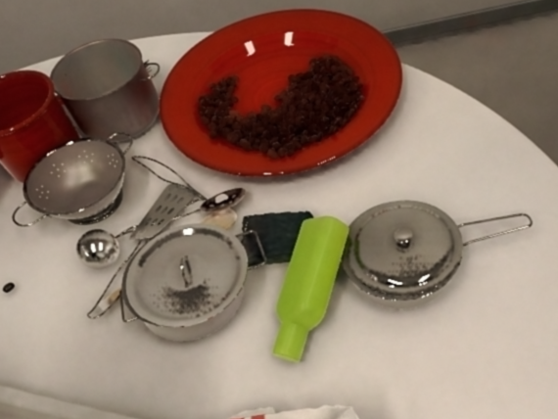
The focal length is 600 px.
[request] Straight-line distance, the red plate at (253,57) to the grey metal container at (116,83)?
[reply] 6.2 inches
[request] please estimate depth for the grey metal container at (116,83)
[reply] 28.3 inches
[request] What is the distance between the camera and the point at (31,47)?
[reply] 36.7 inches
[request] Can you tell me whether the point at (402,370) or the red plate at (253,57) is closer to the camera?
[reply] The point at (402,370)
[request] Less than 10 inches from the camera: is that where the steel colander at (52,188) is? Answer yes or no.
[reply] No
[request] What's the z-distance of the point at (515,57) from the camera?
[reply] 41.3 inches
